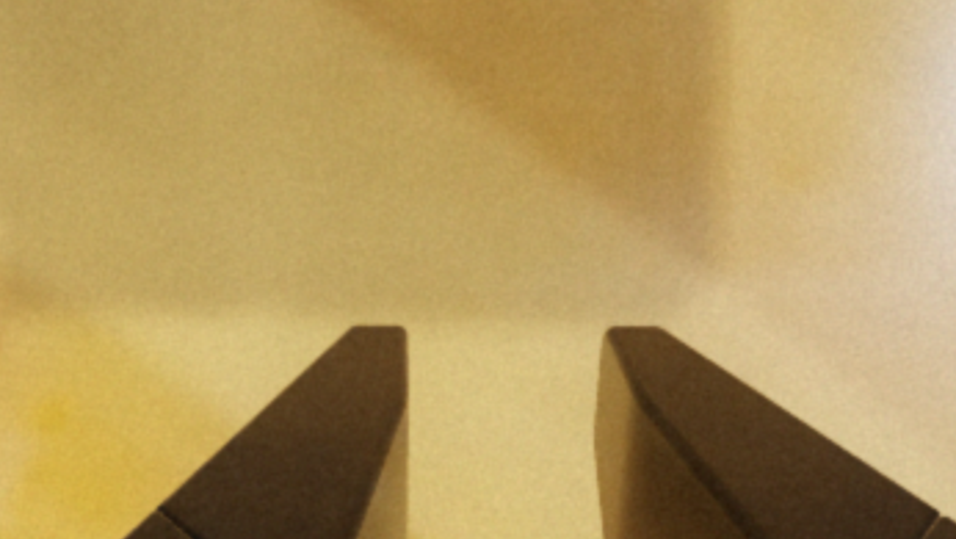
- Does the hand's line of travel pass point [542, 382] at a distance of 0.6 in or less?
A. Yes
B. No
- B
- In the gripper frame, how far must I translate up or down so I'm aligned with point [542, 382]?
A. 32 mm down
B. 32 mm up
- A
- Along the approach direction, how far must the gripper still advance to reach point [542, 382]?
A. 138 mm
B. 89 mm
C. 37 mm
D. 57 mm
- D
